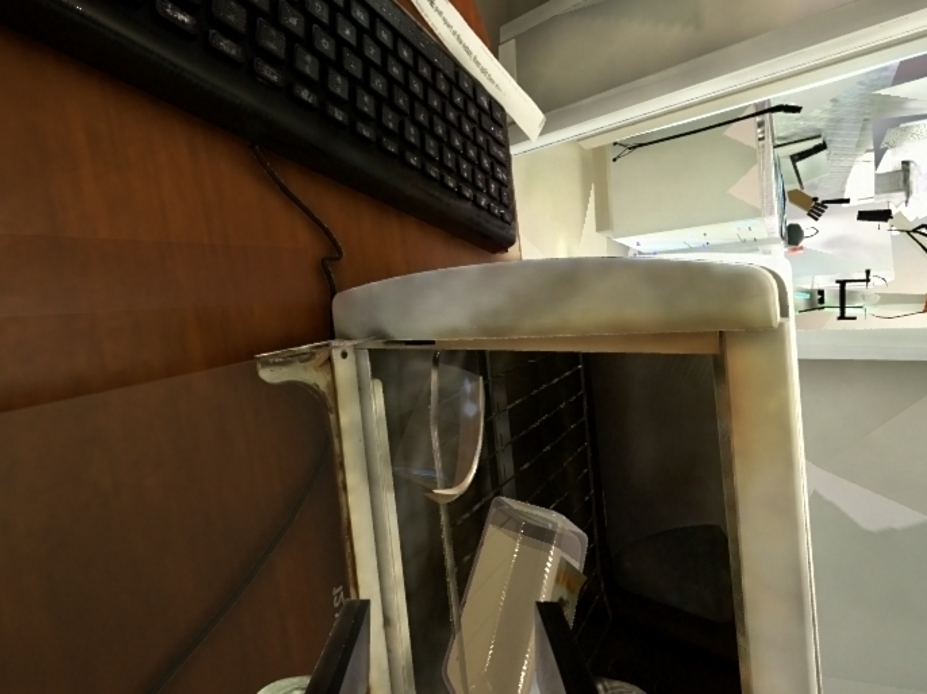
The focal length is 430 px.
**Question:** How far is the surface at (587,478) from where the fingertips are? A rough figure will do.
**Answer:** About 27cm straight-line.

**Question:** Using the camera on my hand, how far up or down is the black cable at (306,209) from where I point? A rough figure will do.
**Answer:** A correction of 15cm up.

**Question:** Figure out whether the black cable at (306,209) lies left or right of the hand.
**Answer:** Easy: left.

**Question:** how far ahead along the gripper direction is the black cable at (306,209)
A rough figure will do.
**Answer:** 9cm or so.

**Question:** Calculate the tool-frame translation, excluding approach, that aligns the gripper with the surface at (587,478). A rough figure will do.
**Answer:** Shift 12cm right and 3cm down.

